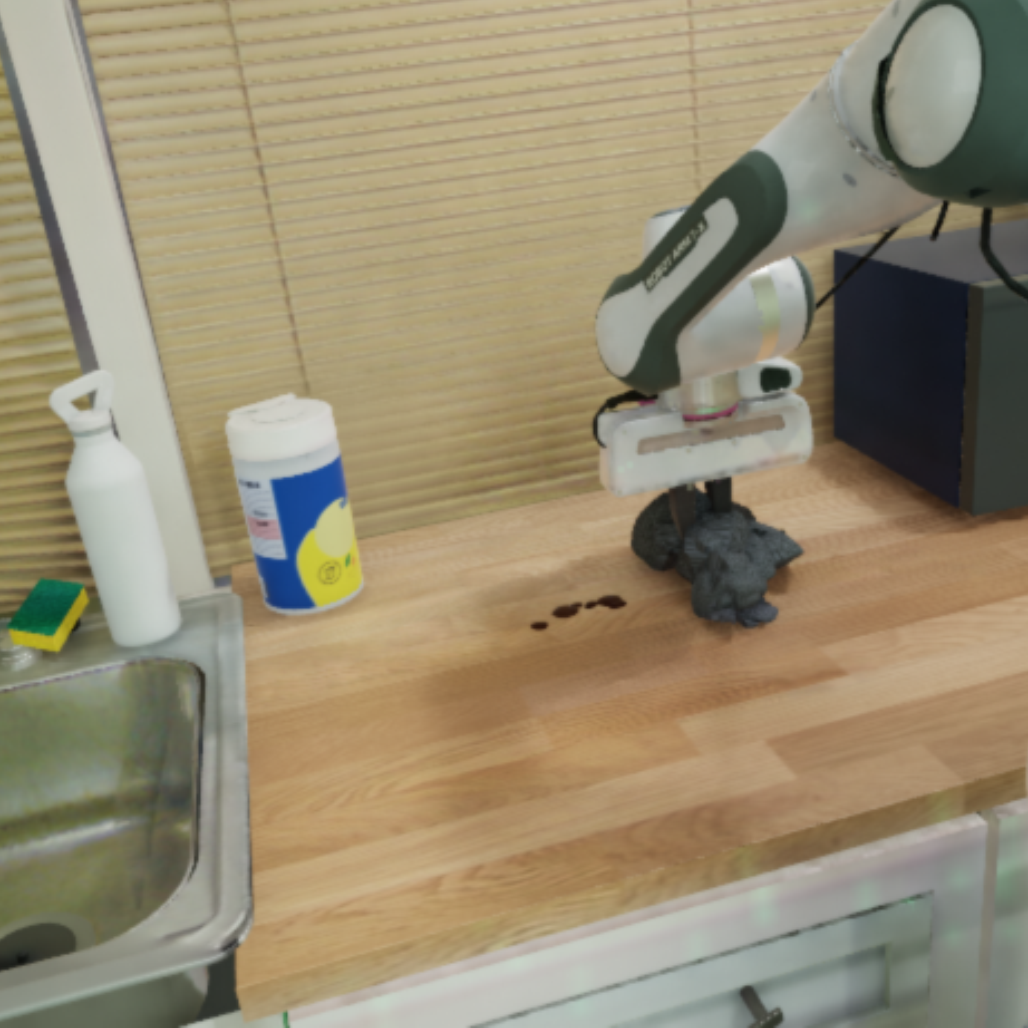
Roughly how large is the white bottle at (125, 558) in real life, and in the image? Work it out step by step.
Physical span ≈ 21.9 cm
Edge pixels: (92, 430), (148, 644)
Span in the image = √((148 − 92)² + (644 − 430)²) = 221 px
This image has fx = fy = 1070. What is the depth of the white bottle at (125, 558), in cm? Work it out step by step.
Distance from the camera = focal length × physical span / span in the image = 1070 × 21.9 / 221 = 106.0 cm
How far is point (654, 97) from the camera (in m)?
1.20
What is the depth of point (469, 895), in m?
0.69
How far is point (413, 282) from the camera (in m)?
1.20
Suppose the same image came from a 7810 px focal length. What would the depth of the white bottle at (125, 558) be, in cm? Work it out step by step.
Distance from the camera = focal length × physical span / span in the image = 7810 × 21.9 / 221 = 773.9 cm
